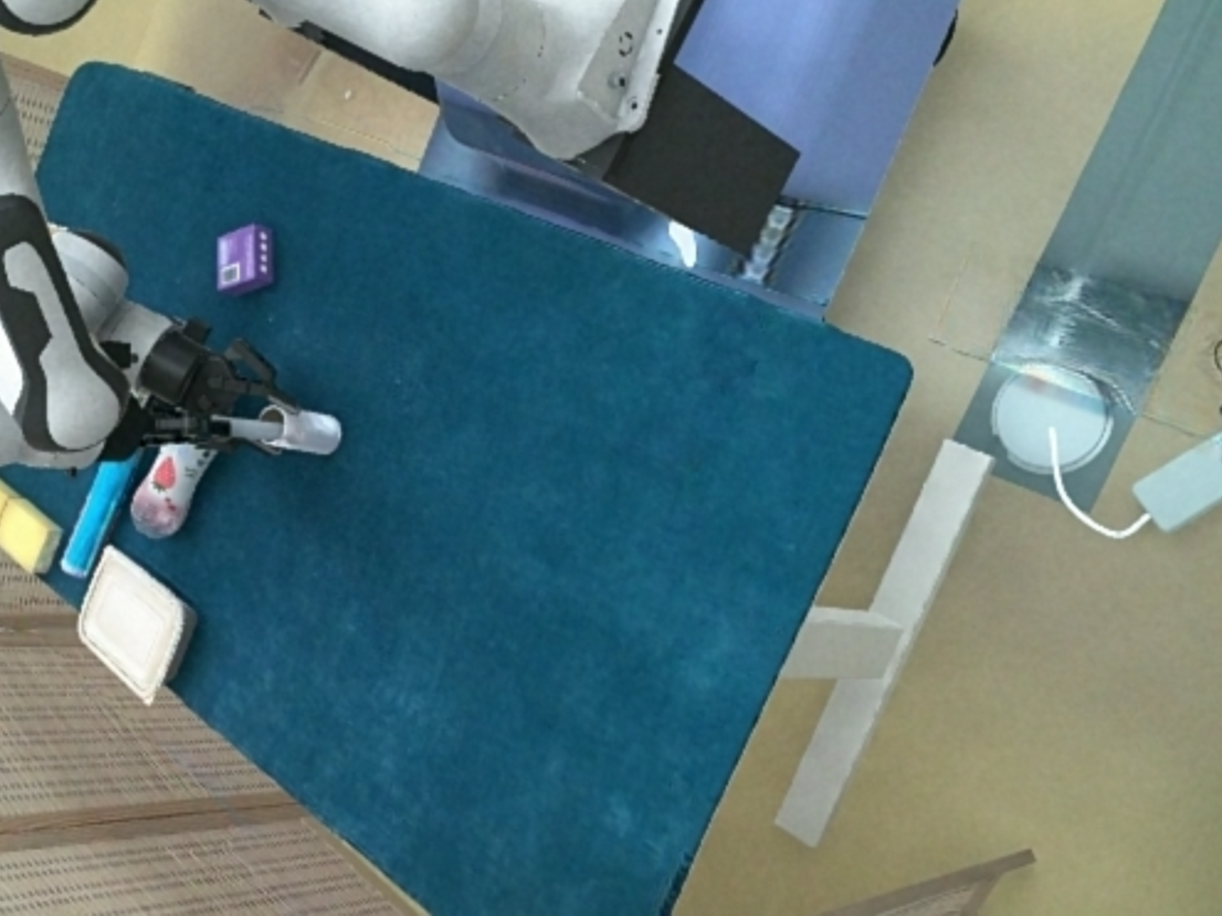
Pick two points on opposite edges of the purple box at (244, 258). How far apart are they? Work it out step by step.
True size ≈ 8.2 cm
Edges: (244, 227), (244, 293)
Apparent size = 293 − 227 = 66 px
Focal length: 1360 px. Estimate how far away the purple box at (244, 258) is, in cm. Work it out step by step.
Distance = focal length × true size ÷ apparent size = 1360 × 8.2 ÷ 66 = 169.0 cm
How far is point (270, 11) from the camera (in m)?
1.720
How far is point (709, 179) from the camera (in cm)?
154.9
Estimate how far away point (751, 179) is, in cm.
160.5
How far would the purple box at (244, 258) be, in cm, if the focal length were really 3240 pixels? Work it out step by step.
Distance = focal length × true size ÷ apparent size = 3240 × 8.2 ÷ 66 = 402.5 cm
